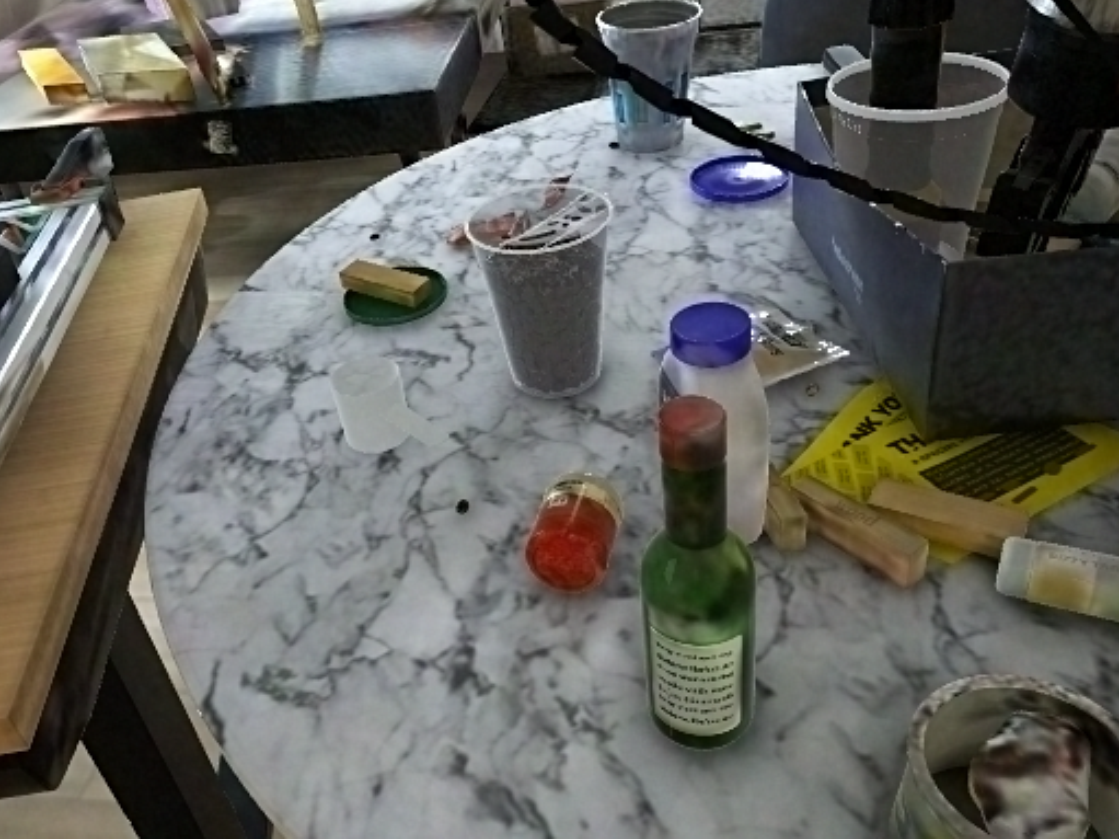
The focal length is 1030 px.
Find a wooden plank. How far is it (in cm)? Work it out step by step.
Location: (874, 550)
Endpoints: (795, 496), (923, 568)
Span in the image = √((923 - 795)² + (568 - 496)²) = 147 px
Physical span ≈ 7.4 cm
Distance from the camera = focal length × physical span / span in the image = 1030 × 7.4 / 147 = 51.9 cm
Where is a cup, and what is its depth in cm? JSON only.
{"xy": [552, 283], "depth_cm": 63.9}
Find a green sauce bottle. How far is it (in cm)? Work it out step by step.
Location: (721, 588)
Endpoints: (639, 602), (757, 602)
Span in the image = 757 - 639 = 118 px
Physical span ≈ 4.8 cm
Distance from the camera = focal length × physical span / span in the image = 1030 × 4.8 / 118 = 41.9 cm
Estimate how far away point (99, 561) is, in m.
0.634
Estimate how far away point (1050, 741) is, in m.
0.387
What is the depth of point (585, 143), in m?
1.053
